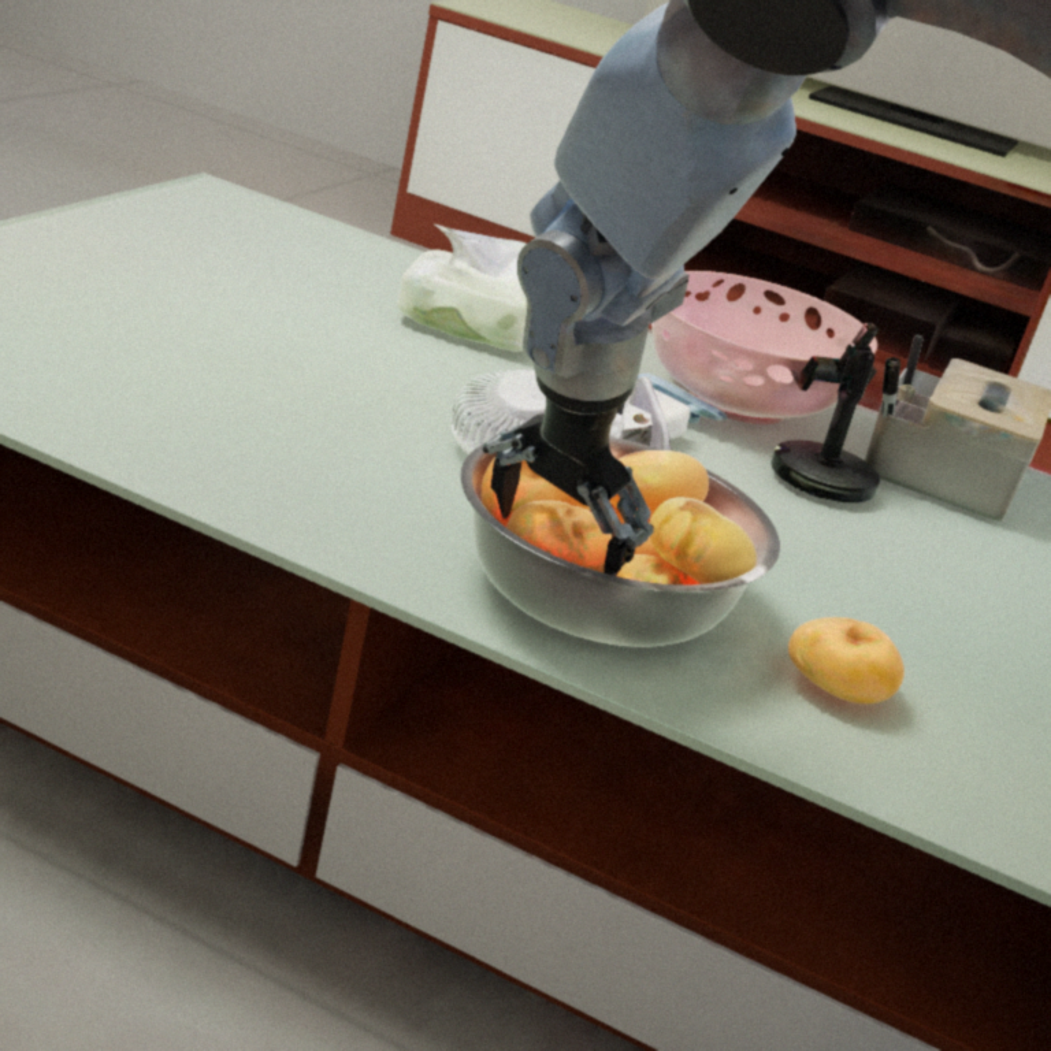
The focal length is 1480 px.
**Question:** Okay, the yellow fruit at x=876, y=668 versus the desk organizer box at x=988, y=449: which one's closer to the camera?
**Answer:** the yellow fruit

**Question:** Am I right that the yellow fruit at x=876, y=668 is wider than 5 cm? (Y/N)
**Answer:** Y

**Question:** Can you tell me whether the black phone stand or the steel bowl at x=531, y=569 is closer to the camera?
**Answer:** the steel bowl

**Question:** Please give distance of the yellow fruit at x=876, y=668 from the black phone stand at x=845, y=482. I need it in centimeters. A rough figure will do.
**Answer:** approximately 40 cm

